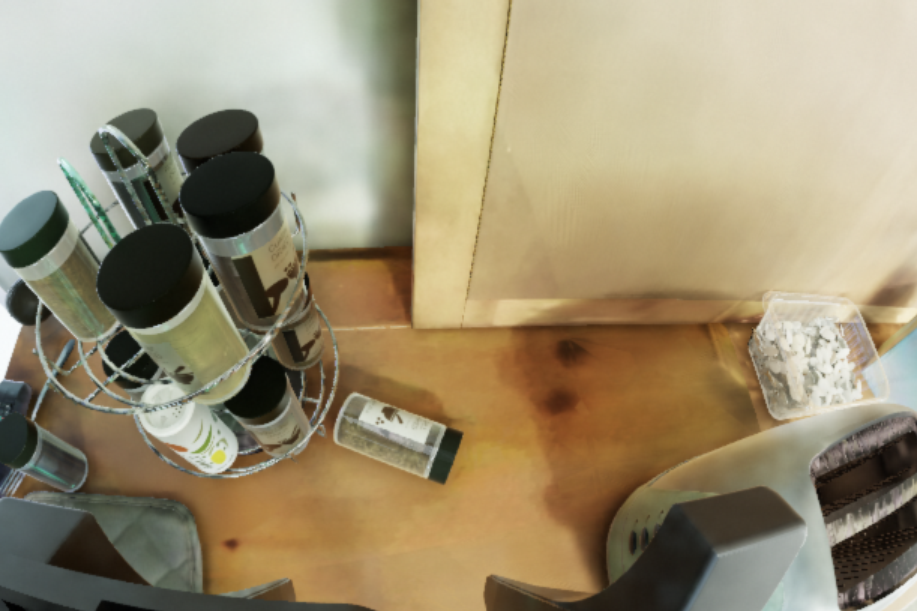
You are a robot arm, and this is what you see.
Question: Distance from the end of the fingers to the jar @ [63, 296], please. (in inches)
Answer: 8.7 inches

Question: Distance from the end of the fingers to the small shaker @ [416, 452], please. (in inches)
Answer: 7.1 inches

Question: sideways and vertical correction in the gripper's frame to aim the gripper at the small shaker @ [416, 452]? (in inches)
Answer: 0.8 inches right and 2.2 inches down

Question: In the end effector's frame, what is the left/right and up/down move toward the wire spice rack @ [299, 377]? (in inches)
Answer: 3.0 inches left and 1.3 inches down

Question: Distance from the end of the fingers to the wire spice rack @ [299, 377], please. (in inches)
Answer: 10.4 inches

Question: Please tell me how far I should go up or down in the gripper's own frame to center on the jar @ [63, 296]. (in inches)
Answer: 3.3 inches up

